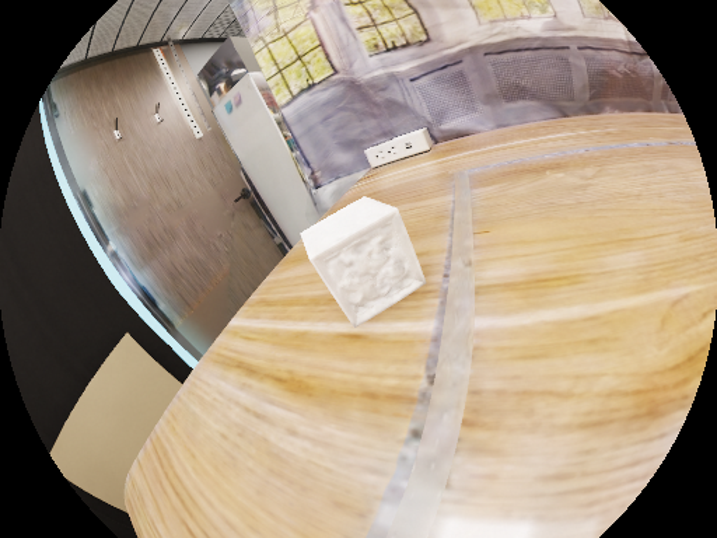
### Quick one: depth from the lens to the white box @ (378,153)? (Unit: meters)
0.500

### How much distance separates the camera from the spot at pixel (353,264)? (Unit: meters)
0.132

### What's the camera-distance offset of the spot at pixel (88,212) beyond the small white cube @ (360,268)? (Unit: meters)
0.538

